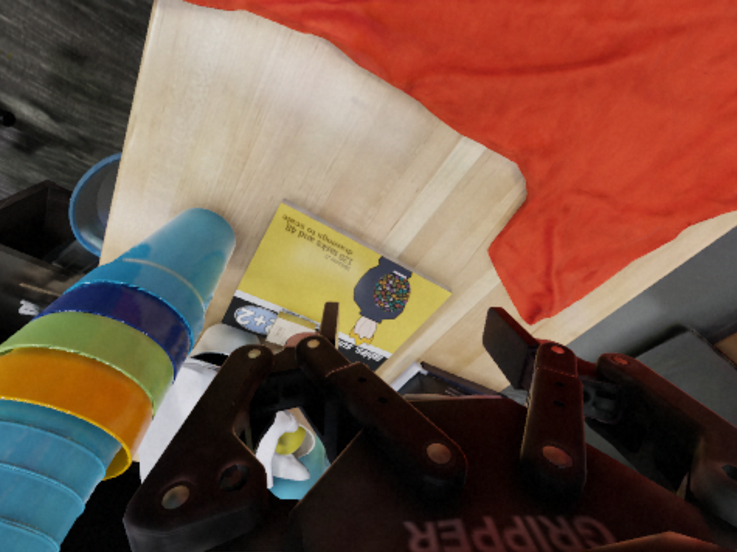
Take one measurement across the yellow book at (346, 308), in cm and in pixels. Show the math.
Real span: about 22.6 cm
Endpoints: (251, 259), (406, 339)
Span in the image = sqrt((406 - 251)^2 + (339 - 259)^2) = 174 px
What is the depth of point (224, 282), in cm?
39.3
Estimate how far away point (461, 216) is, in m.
0.350
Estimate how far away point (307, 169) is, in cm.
31.6
